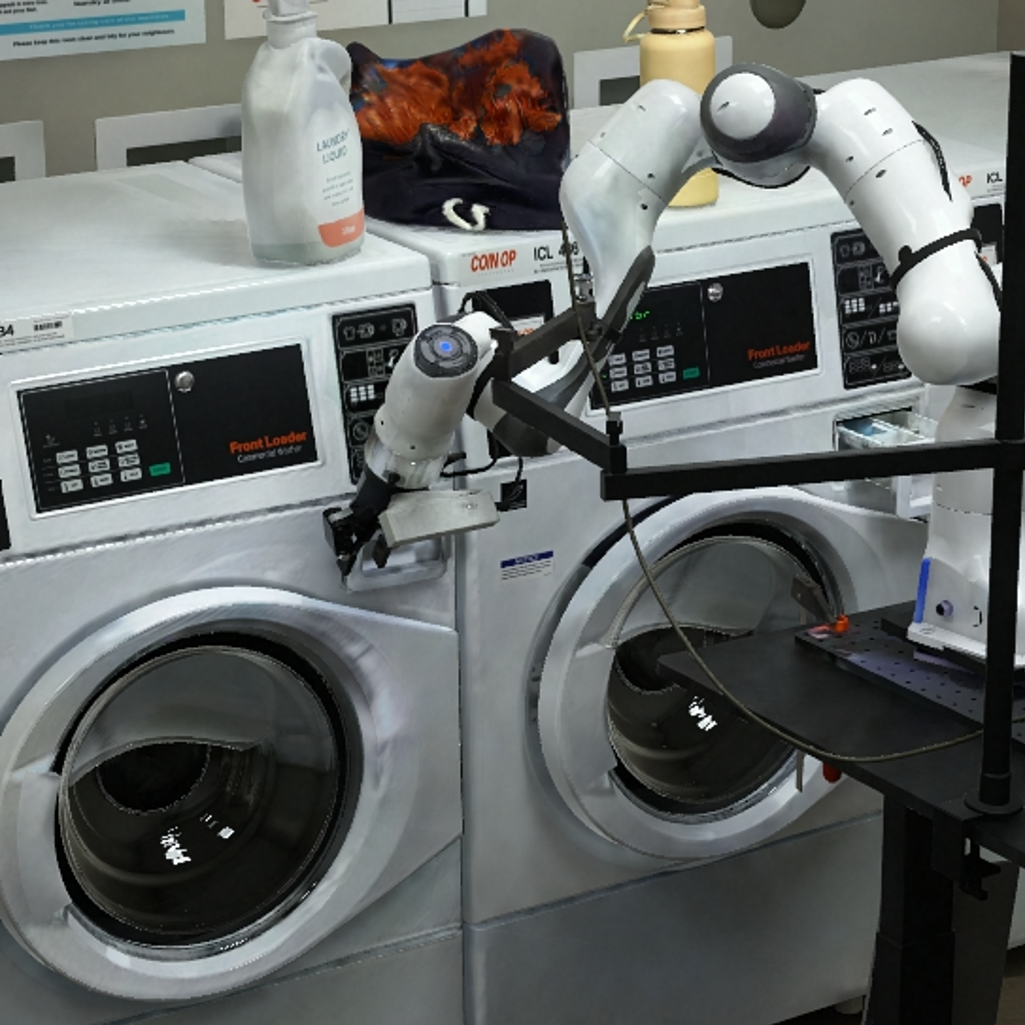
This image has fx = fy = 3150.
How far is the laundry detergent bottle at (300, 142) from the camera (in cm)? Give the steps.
Real span ~ 27.2 cm
Opposite edges: (294, 13), (306, 264)
Apparent span = sqrt((306 - 294)**2 + (264 - 13)**2) = 251 px
Depth = focal length * real span / apparent span = 3150 * 27.2 / 251 = 341.4 cm
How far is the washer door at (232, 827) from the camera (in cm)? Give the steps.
Real span ~ 47.3 cm
Opposite edges: (232, 587), (232, 991)
Apparent span = 991 - 587 = 404 px
Depth = focal length * real span / apparent span = 3150 * 47.3 / 404 = 368.8 cm
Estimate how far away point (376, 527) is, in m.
3.452
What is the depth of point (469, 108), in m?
3.722
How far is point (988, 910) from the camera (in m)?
3.681
